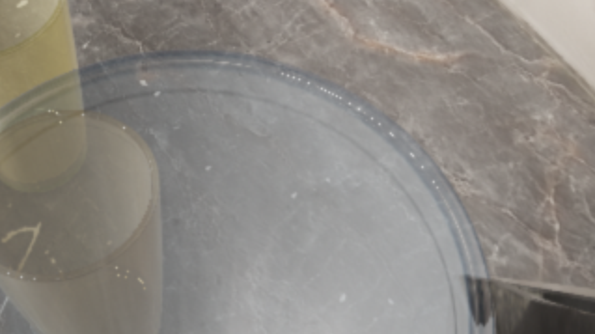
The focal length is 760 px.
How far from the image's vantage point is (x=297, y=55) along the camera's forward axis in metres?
0.546

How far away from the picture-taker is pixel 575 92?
0.538 metres

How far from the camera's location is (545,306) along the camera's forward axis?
0.095 metres

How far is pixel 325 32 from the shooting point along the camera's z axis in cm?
56.0
